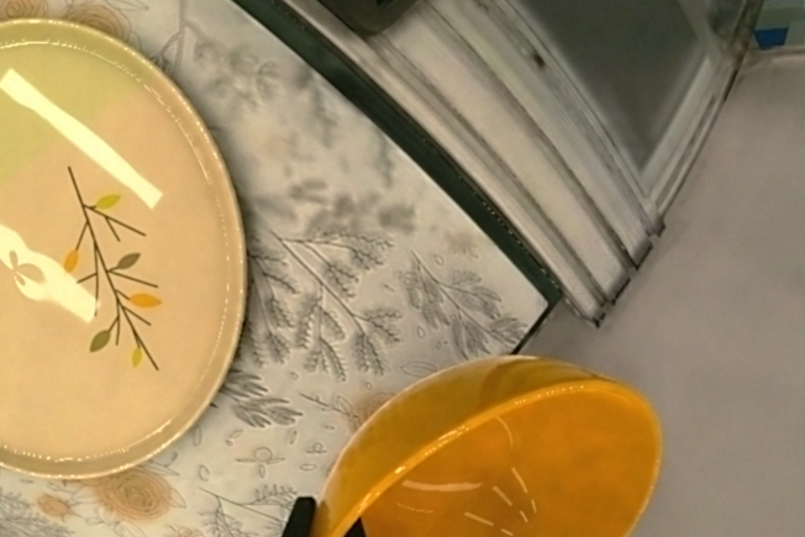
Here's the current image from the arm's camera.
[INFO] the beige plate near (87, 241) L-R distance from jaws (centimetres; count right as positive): -10.0
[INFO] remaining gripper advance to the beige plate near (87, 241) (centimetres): 6.3
